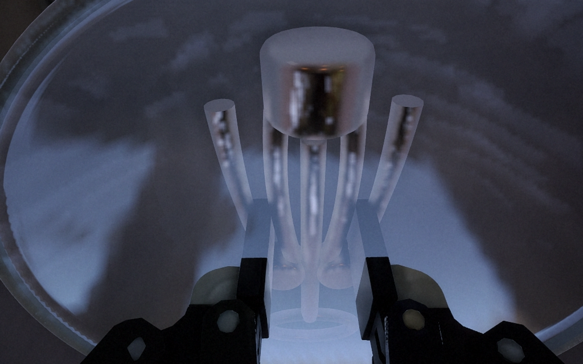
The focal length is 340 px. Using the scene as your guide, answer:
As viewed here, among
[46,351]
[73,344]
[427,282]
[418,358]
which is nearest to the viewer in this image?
[418,358]

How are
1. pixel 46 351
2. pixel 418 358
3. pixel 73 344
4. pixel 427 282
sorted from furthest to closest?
pixel 46 351 → pixel 73 344 → pixel 427 282 → pixel 418 358

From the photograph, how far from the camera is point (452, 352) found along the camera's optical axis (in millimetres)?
77

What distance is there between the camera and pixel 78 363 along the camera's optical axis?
0.158 metres

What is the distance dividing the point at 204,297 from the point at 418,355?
0.167 feet

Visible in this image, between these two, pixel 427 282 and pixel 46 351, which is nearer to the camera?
pixel 427 282

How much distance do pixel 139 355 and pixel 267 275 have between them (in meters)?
0.035

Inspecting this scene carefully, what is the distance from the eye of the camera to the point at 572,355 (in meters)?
0.154

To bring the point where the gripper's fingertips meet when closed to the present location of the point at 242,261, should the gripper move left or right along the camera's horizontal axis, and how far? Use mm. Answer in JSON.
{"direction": "left", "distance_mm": 20}

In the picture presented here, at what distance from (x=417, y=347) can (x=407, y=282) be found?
2.1 centimetres

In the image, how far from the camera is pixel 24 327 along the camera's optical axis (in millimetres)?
145

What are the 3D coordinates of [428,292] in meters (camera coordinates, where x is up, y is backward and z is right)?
(-0.028, -0.088, 0.035)

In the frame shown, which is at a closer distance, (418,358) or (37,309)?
(418,358)

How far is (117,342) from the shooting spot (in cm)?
7.3

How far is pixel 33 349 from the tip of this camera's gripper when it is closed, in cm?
13.4

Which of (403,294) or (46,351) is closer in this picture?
(403,294)

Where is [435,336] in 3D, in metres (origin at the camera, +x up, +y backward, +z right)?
(-0.033, -0.074, 0.031)

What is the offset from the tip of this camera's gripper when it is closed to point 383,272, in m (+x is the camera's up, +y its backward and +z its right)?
(-0.011, 0.030, 0.017)

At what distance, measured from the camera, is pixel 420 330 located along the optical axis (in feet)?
0.245

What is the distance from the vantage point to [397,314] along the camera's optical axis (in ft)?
0.255

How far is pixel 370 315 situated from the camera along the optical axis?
8.8cm

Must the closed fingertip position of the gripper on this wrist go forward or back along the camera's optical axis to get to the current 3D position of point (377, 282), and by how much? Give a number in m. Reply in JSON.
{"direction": "back", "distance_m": 0.032}

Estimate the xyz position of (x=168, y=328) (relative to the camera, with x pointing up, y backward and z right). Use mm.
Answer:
(-34, -81, -29)

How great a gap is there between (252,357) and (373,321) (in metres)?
0.035

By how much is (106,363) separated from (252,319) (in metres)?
0.030

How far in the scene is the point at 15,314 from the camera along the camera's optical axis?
142 mm
